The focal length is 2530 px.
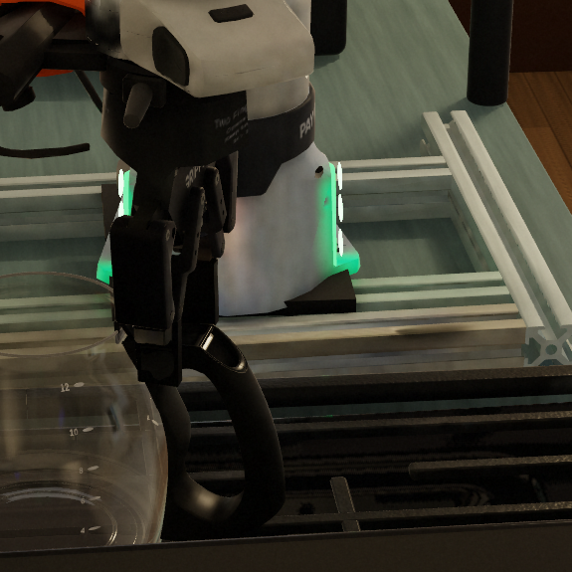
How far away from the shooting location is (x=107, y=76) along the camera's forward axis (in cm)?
123.9

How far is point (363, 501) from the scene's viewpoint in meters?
1.541

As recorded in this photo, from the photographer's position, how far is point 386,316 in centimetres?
175.6

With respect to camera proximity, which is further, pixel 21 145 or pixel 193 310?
pixel 21 145

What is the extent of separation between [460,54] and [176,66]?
3.744 feet

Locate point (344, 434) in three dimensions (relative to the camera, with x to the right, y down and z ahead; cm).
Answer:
(3.5, 8.9, 151.8)

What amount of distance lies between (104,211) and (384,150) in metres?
0.314

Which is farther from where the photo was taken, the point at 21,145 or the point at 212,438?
the point at 21,145

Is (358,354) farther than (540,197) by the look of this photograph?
No

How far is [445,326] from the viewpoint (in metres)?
1.744

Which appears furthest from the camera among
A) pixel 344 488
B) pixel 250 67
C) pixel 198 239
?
pixel 344 488

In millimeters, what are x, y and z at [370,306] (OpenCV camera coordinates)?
(59, 15, 1778)

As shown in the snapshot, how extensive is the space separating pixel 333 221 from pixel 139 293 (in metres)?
0.554

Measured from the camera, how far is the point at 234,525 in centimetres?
135.7

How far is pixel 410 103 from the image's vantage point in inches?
86.33

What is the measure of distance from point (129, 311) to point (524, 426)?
1.198ft

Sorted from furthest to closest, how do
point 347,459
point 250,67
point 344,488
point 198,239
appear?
point 347,459
point 344,488
point 198,239
point 250,67

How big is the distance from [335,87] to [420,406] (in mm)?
537

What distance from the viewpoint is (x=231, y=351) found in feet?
4.386

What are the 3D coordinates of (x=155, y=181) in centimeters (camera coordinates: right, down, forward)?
(-6.4, -5.2, 124.8)

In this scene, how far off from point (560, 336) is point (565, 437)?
17.5cm

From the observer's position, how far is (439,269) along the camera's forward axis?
1.908 meters

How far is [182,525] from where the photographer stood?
136.5 cm
